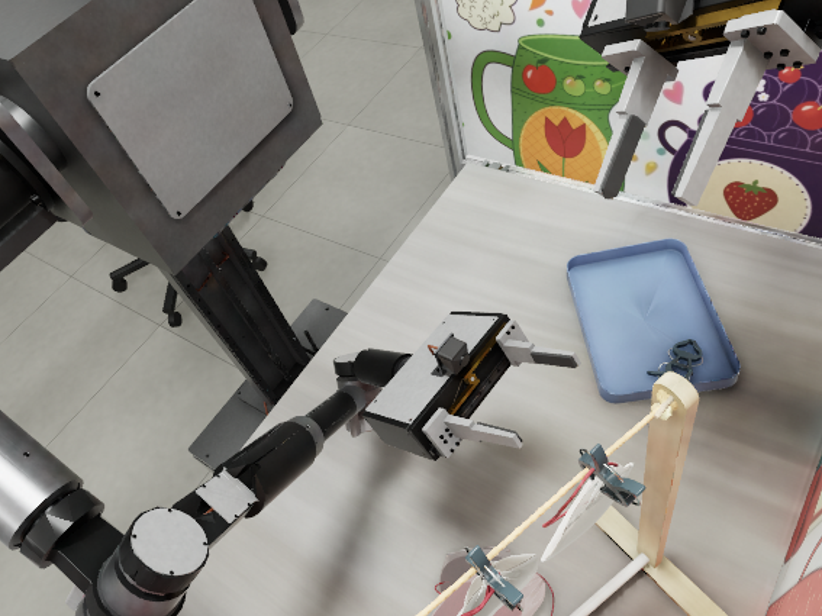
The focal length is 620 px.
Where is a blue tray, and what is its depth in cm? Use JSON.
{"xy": [666, 281], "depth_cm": 98.6}
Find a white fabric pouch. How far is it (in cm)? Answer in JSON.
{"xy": [586, 502], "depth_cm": 40.8}
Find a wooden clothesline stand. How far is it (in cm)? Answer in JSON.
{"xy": [673, 410], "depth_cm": 41.6}
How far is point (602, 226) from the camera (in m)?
1.09
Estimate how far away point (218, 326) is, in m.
1.19
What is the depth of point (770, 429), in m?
0.82
